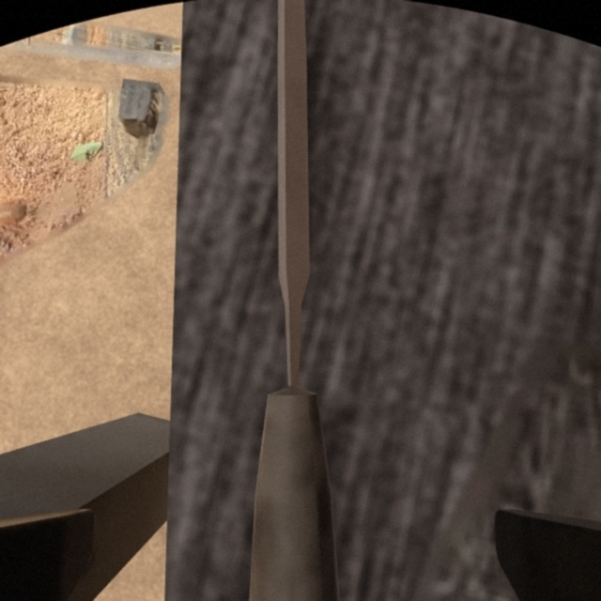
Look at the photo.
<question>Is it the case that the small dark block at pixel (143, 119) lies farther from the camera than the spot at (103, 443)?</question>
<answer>yes</answer>
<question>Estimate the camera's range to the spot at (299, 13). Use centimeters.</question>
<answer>13.1</answer>
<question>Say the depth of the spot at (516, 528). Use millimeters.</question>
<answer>92</answer>
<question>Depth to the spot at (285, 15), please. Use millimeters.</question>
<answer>126</answer>
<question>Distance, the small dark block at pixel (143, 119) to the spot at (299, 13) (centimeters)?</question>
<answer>98.1</answer>
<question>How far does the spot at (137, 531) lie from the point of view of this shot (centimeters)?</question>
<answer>66.0</answer>
